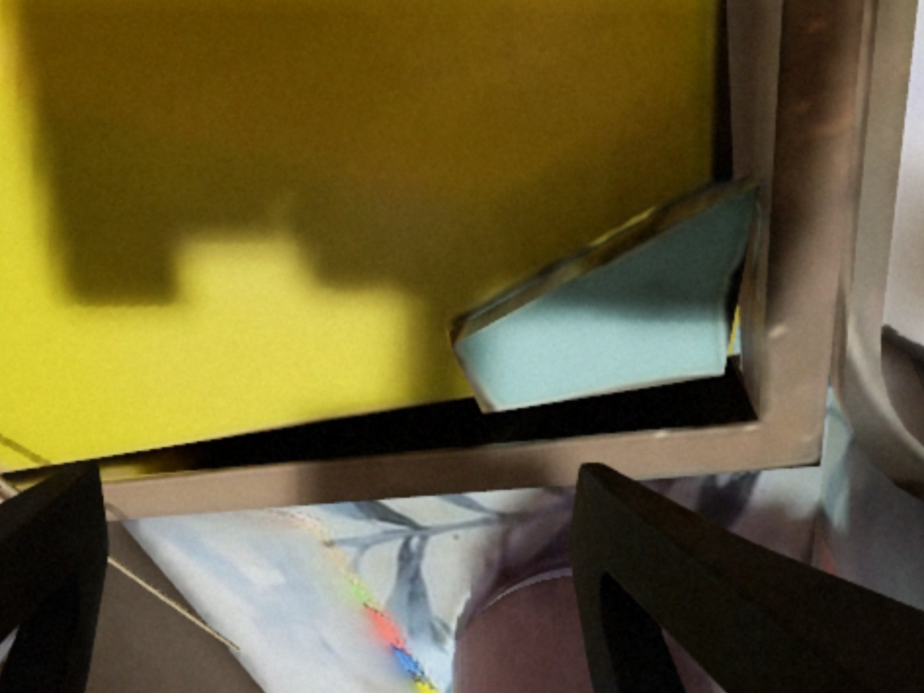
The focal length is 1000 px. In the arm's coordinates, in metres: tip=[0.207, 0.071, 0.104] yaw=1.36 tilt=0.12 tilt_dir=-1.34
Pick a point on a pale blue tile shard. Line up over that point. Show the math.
Pale blue tile shard: at (581, 317)
Spot straight below the gripper: (367, 320)
Gap right in the picture ≈ 0.035 m
Gap up in the picture ≈ 0.003 m
Picture right, in the arm's axes = (cos(yaw), sin(yaw)) = (cos(1.36), sin(1.36)) = (0.209, 0.978)
Picture up, in the arm's axes = (-sin(yaw), cos(yaw)) = (-0.978, 0.209)
Move = gap right × picture right + gap up × picture up = 0.035 × (0.209, 0.978) + 0.003 × (-0.978, 0.209) = (0.004, 0.035) m
New position = tip + move = (0.207, 0.071) + (0.004, 0.035) = (0.211, 0.106) m
Length of the move = √(0.004² + 0.035²) = 0.035 m
Lined up already (within 0.02 m)? 0.035 ≥ 0.02, so no
